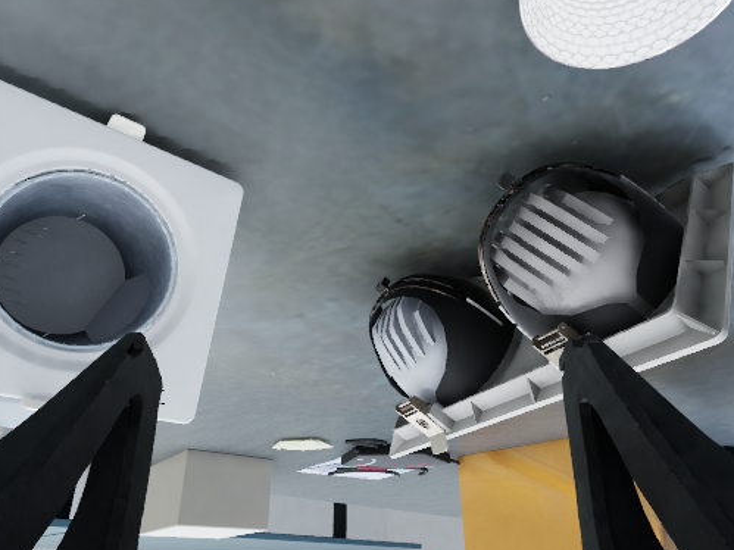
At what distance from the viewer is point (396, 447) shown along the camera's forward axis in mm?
434

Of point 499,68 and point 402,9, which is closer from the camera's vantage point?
point 402,9

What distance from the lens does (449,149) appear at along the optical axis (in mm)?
317

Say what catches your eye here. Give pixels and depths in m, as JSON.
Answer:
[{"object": "beige box", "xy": [189, 499], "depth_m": 0.935}, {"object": "cream scrap", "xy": [291, 446], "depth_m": 0.925}]

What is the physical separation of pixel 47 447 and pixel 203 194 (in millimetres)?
237

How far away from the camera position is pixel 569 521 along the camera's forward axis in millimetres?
877

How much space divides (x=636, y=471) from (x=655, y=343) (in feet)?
0.626

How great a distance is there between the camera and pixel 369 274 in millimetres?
442

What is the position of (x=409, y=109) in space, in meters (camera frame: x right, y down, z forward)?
(0.021, -0.083, 0.291)

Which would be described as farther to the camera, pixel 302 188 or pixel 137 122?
pixel 302 188

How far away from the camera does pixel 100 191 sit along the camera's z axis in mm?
299

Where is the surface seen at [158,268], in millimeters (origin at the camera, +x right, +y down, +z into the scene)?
(-113, -4, 314)

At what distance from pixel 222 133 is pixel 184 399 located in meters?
0.138

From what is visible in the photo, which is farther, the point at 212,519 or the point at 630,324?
the point at 212,519

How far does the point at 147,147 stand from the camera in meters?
0.296

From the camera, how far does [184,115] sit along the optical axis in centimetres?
29.3

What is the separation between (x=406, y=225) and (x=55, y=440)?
1.013 ft

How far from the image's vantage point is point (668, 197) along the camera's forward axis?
330 millimetres
